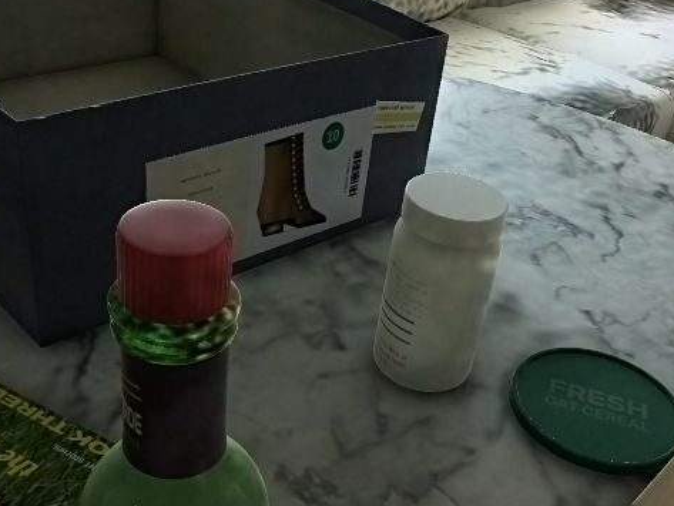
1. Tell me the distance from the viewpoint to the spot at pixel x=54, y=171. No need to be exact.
0.37 m
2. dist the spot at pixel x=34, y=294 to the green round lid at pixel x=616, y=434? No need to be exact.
0.28 m
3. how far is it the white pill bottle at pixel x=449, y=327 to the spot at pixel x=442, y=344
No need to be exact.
0.01 m
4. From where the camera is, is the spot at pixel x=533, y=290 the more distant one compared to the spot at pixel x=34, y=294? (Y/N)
Y
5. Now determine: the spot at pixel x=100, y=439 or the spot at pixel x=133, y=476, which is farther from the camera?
the spot at pixel x=100, y=439
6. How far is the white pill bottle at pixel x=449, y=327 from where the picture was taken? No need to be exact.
0.39 m
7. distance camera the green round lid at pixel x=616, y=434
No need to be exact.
0.40 m
